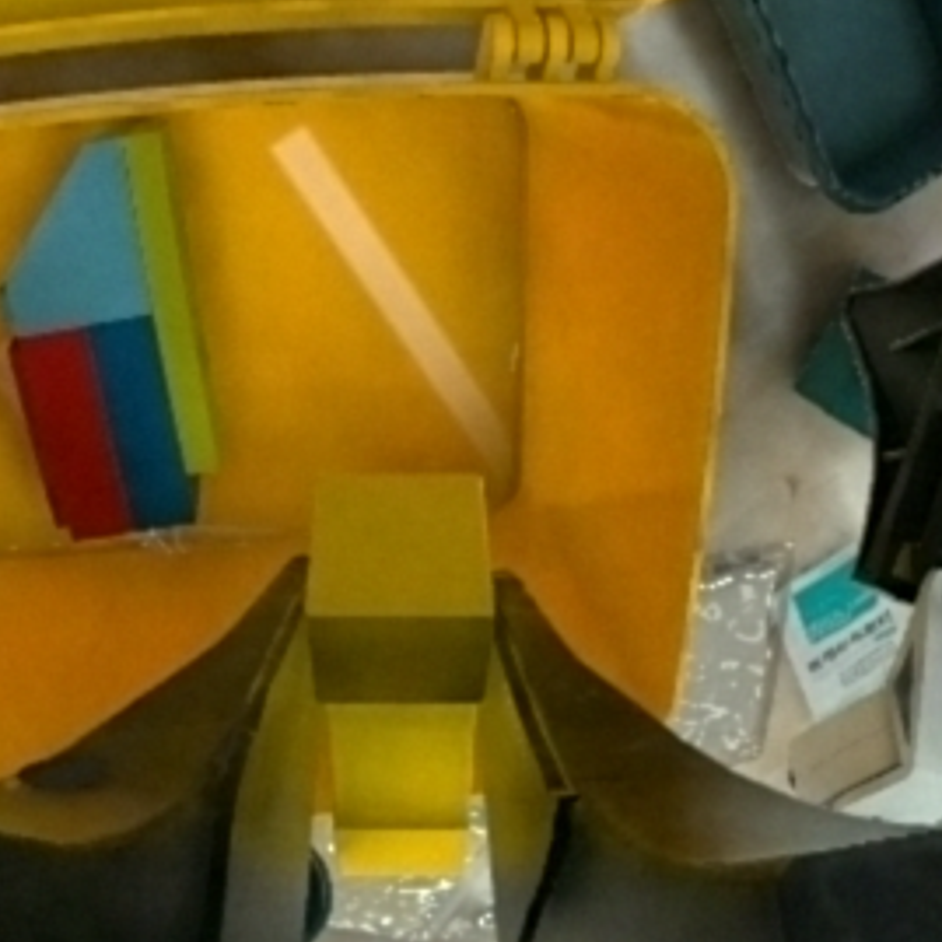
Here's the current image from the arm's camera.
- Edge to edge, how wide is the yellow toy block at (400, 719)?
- My estimate is 23 mm.
